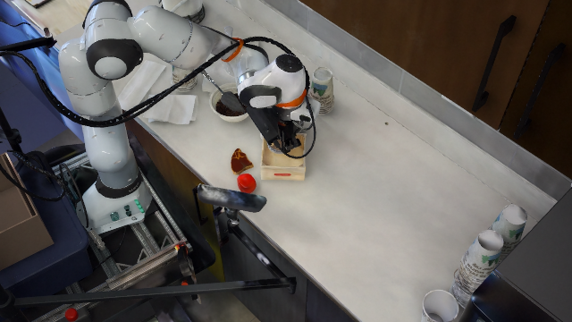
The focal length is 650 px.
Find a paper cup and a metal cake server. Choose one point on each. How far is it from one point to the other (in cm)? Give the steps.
Paper cup: at (441, 300), depth ≈ 166.4 cm
Metal cake server: at (232, 105), depth ≈ 212.9 cm
Offset across the image ≈ 78.4 cm
Depth offset = 212.9 - 166.4 = 46.5 cm
Straight-line distance = sqrt(offset across the image^2 + depth offset^2) = sqrt(78.4^2 + 46.5^2) = 91.2 cm
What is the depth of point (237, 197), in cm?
159.0
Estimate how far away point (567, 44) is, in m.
1.070
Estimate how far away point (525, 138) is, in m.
1.265
